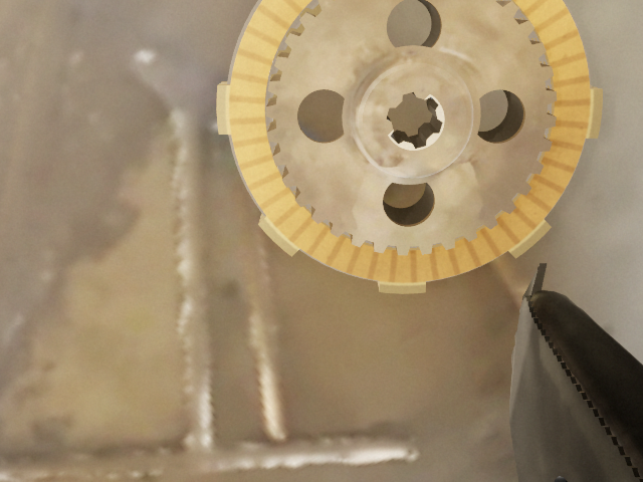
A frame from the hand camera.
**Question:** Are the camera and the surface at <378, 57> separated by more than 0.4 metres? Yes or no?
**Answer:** No.

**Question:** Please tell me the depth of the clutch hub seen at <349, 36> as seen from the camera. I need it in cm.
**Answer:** I'd say 25.0 centimetres.

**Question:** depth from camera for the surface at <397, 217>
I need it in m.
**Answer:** 0.277 metres, roughly.

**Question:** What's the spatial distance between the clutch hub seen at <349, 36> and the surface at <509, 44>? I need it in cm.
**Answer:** It's about 4.9 centimetres.

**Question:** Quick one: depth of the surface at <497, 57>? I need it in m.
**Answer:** Close to 0.251 metres.

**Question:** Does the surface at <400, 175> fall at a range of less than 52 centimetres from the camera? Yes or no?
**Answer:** Yes.

